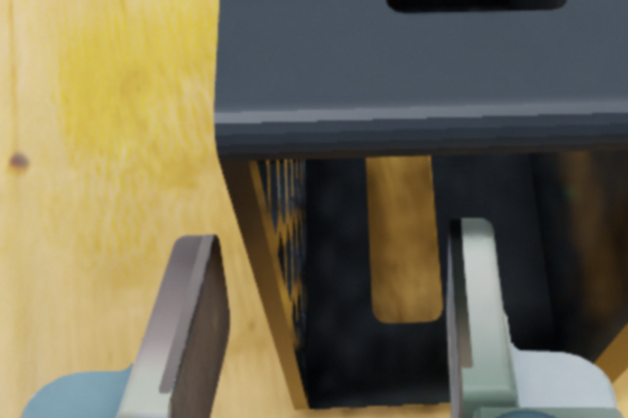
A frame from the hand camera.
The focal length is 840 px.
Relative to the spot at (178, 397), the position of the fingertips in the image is higher.
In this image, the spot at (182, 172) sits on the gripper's left.
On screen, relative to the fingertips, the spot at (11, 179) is higher.
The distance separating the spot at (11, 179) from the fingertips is 15 centimeters.
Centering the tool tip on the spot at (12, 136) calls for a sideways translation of 10 centimeters to the left.
